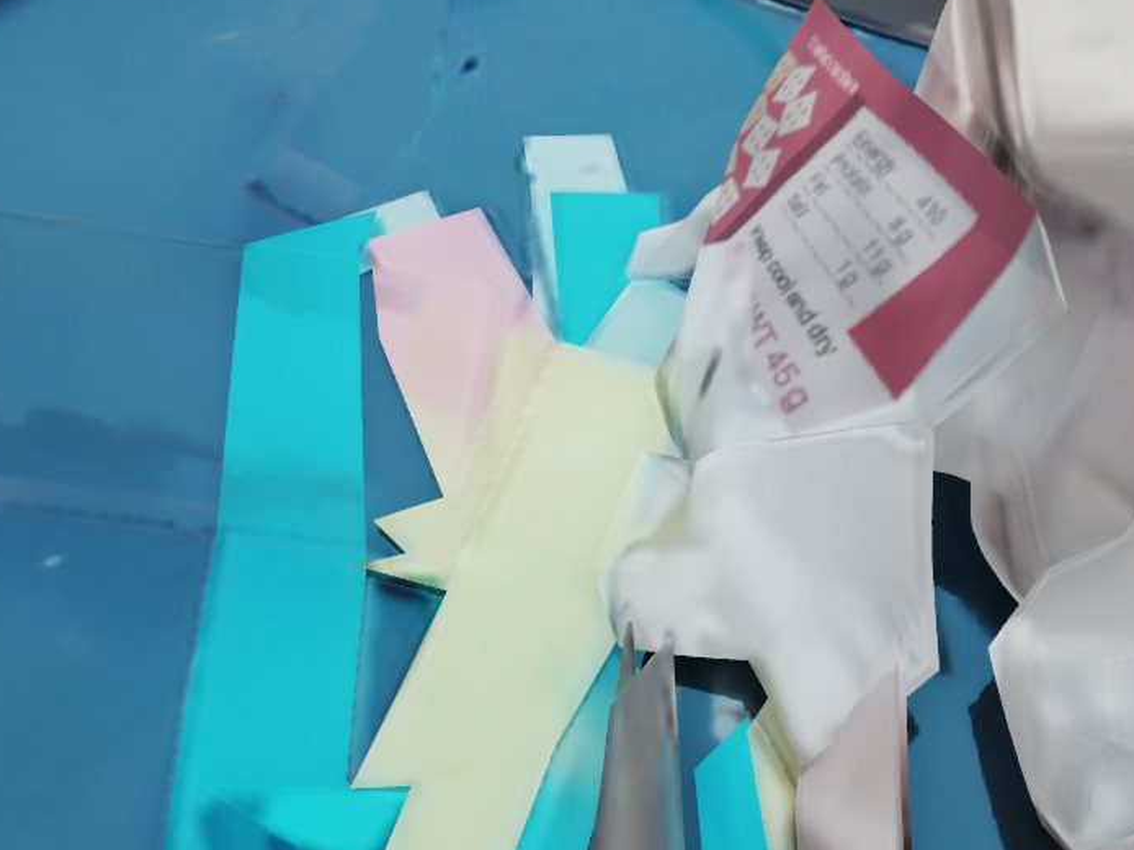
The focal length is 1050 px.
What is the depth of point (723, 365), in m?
0.26
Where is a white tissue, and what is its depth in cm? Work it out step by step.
Location: (772, 576)
Edge pixels: (603, 601), (934, 593)
Size in pixels = √((934 − 603)² + (601 − 593)²) = 331 px
True size ≈ 7.5 cm
Distance from the camera = focal length × true size ÷ size in pixels = 1050 × 7.5 ÷ 331 = 23.8 cm
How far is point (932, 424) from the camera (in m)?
0.22
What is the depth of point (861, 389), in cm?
23.2
